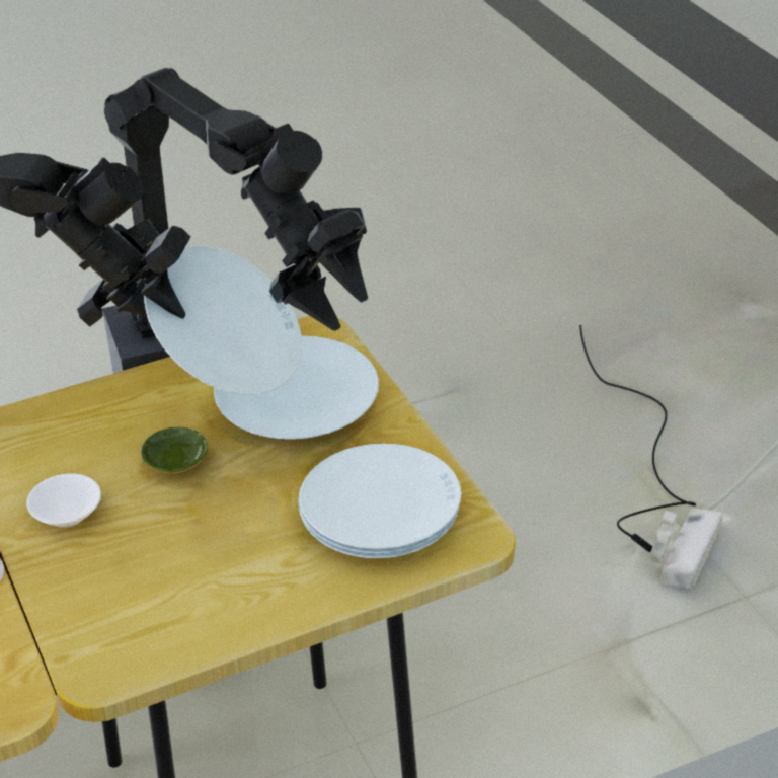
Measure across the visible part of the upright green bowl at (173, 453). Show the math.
Physical size ≈ 9.0 cm
Edges: (141, 449), (207, 449)
Apparent size = 207 - 141 = 66 px
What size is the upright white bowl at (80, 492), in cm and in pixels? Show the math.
Physical size ≈ 9.5 cm
Edges: (27, 500), (100, 500)
Apparent size = 100 - 27 = 73 px
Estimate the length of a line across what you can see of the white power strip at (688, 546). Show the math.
Physical size ≈ 6.5 cm
Edges: (675, 540), (707, 554)
Apparent size = sqrt((707 - 675)^2 + (554 - 540)^2) = 35 px
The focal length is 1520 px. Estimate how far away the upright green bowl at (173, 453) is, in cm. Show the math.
Distance from the camera = focal length * physical size / apparent size = 1520 * 9.0 / 66 = 207.3 cm
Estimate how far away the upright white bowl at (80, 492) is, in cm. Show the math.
Distance from the camera = focal length * physical size / apparent size = 1520 * 9.5 / 73 = 197.8 cm
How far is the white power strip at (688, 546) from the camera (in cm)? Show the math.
Distance from the camera = focal length * physical size / apparent size = 1520 * 6.5 / 35 = 282.3 cm
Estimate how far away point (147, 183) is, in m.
2.120
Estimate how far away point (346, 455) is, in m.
2.009
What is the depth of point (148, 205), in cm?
214.1
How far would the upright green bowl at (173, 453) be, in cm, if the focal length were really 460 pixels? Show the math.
Distance from the camera = focal length * physical size / apparent size = 460 * 9.0 / 66 = 62.7 cm
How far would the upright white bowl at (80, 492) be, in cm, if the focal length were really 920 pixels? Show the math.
Distance from the camera = focal length * physical size / apparent size = 920 * 9.5 / 73 = 119.7 cm
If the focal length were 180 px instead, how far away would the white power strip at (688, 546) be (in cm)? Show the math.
Distance from the camera = focal length * physical size / apparent size = 180 * 6.5 / 35 = 33.4 cm
